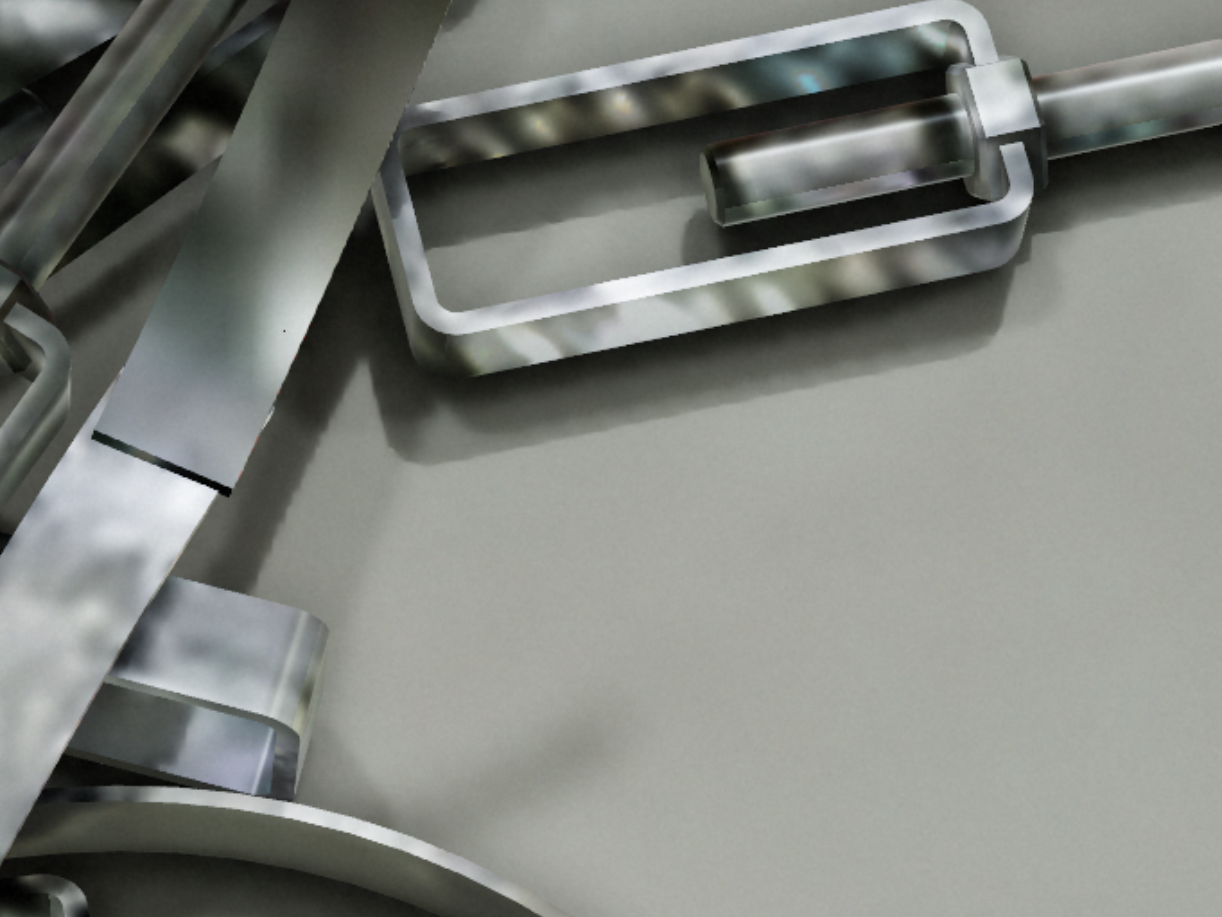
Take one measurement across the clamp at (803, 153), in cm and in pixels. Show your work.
Real size ≈ 3.2 cm
Endpoints: (778, 30), (834, 301)
Size in pixels = sqrt((834 - 778)^2 + (301 - 30)^2) = 277 px
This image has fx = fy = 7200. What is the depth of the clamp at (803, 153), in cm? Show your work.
Distance from the camera = focal length * real size / size in pixels = 7200 * 3.2 / 277 = 83.2 cm
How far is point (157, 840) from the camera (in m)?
0.806
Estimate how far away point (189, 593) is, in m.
0.789
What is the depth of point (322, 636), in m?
0.791
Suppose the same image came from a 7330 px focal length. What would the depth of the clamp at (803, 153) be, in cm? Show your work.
Distance from the camera = focal length * real size / size in pixels = 7330 * 3.2 / 277 = 84.7 cm
